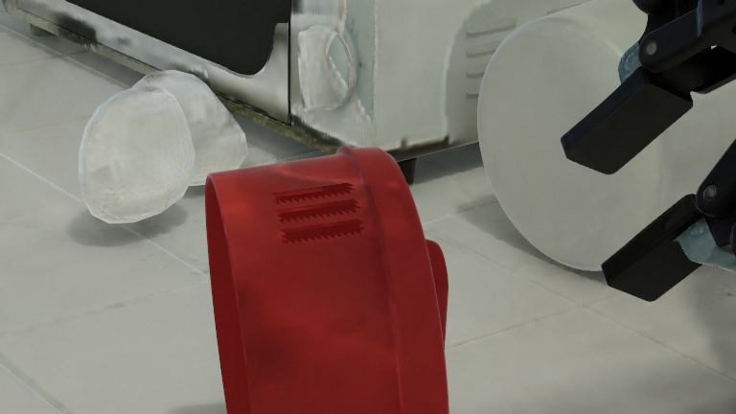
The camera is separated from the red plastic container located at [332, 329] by 21.3 inches.
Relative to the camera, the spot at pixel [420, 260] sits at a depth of 21.6 inches.
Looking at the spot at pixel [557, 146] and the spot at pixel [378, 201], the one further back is the spot at pixel [557, 146].
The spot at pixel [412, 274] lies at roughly 21.5 inches from the camera.
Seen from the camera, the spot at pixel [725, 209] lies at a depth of 20.4 inches.
